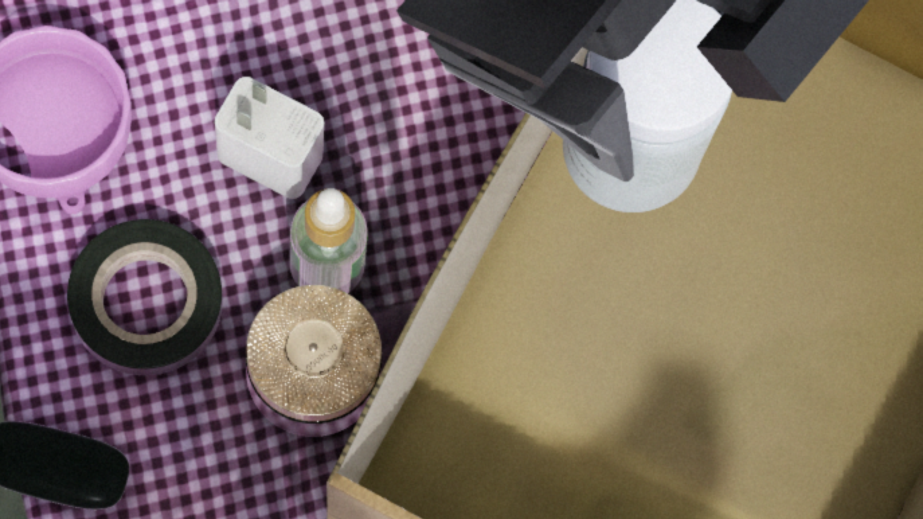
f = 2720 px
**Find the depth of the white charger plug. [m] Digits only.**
1.094

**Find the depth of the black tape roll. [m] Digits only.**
1.107

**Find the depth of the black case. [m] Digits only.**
1.096

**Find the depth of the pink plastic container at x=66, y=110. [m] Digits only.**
1.144

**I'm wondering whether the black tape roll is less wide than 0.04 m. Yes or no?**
no

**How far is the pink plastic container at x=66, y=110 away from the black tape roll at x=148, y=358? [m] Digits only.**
0.116

